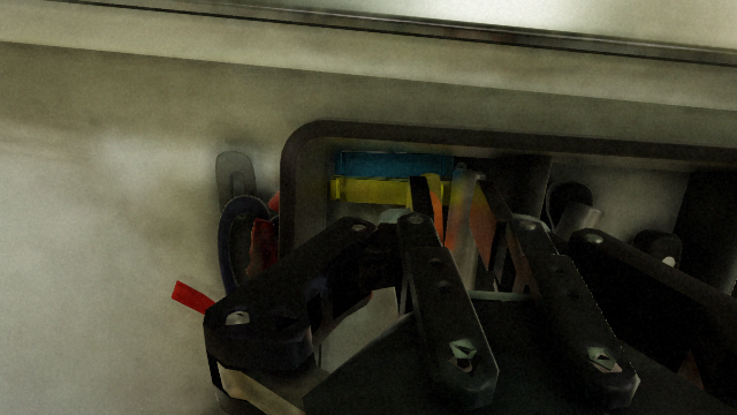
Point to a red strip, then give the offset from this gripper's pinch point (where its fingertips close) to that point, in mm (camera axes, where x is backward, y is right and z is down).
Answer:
(188, 293), offset (-75, -147, 58)

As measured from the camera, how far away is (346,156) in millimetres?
201

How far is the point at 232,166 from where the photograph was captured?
0.209m

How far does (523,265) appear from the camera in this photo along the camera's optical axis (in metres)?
0.104

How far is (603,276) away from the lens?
0.406 ft

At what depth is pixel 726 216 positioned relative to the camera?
19.5 cm

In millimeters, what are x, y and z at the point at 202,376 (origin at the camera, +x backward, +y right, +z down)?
(-263, -112, 114)

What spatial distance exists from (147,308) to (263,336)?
0.211 meters

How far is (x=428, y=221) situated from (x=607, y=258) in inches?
2.01

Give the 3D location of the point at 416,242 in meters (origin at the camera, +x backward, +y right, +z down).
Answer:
(-0.112, 0.014, 0.010)

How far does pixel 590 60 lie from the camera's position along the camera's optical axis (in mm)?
74

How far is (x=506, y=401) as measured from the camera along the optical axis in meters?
0.070

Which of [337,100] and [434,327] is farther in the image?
[337,100]

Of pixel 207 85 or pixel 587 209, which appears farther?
pixel 207 85

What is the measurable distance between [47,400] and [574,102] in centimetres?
38.9

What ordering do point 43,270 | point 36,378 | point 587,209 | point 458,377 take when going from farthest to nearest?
point 36,378 → point 43,270 → point 587,209 → point 458,377

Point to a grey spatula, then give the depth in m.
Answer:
(222, 170), 0.210 m

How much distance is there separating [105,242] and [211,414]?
0.137 meters

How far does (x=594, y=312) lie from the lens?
0.270ft

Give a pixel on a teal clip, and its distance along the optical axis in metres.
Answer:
(349, 160), 0.202 metres
